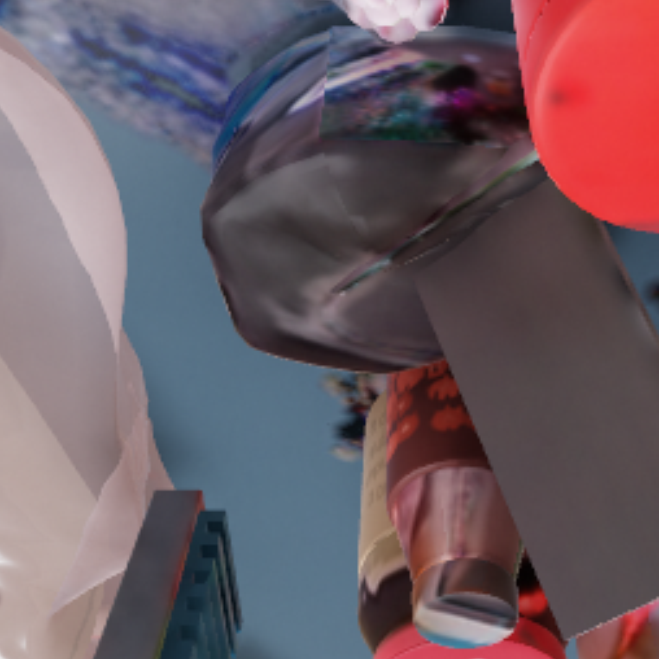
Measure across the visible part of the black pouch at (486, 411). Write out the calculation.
True size ≈ 13.9 cm
Opposite edges: (305, 39), (593, 629)
Size in the image = √((593 − 305)² + (629 − 39)²) = 657 px
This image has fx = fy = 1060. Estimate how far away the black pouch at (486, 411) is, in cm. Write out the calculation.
Distance from the camera = focal length × true size / size in the image = 1060 × 13.9 / 657 = 22.4 cm
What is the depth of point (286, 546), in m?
0.377
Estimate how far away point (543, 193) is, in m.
0.214
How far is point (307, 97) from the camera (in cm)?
22.3
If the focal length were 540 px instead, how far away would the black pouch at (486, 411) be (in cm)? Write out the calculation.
Distance from the camera = focal length × true size / size in the image = 540 × 13.9 / 657 = 11.4 cm
